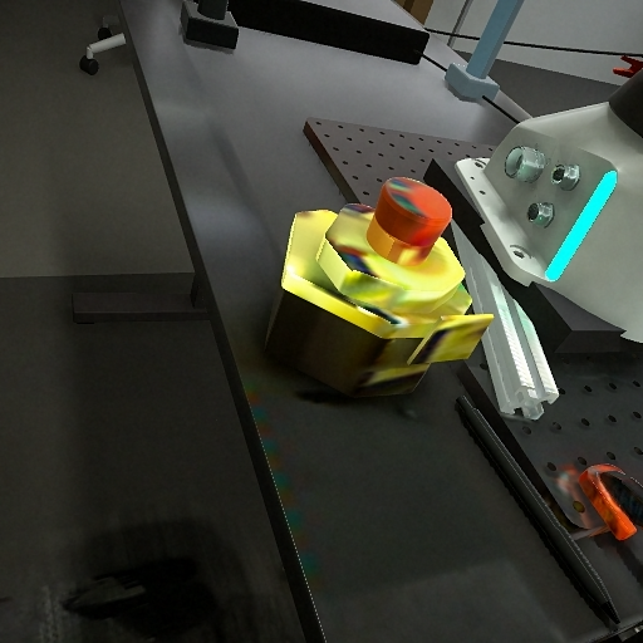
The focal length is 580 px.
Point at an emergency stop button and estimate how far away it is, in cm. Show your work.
Position in the image: (354, 319)
Edge pixels: (266, 336), (458, 262)
Apparent size = sqrt((458 - 266)**2 + (336 - 262)**2) = 206 px
Real size ~ 11.7 cm
Depth = focal length * real size / apparent size = 580 * 11.7 / 206 = 32.9 cm
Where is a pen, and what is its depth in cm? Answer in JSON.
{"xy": [513, 476], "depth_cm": 32.2}
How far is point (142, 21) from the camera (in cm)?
68.3
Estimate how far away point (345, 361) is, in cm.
32.3
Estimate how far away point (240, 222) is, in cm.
43.8
